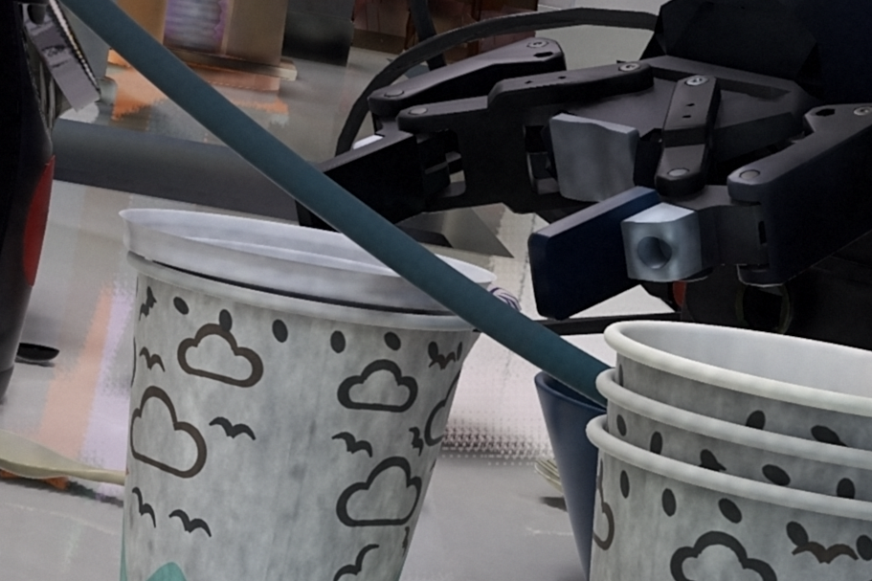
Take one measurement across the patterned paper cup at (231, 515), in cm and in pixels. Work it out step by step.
True size ≈ 7.0 cm
Endpoints: (124, 494), (408, 551)
Size in pixels = √((408 - 124)² + (551 - 494)²) = 290 px
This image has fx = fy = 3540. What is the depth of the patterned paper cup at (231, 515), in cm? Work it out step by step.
Distance from the camera = focal length × true size / size in pixels = 3540 × 7.0 / 290 = 85.4 cm
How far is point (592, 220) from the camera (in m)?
0.848
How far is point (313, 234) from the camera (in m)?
0.908
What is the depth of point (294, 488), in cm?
83.3
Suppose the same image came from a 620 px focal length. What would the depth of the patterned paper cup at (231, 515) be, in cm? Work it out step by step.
Distance from the camera = focal length × true size / size in pixels = 620 × 7.0 / 290 = 15.0 cm
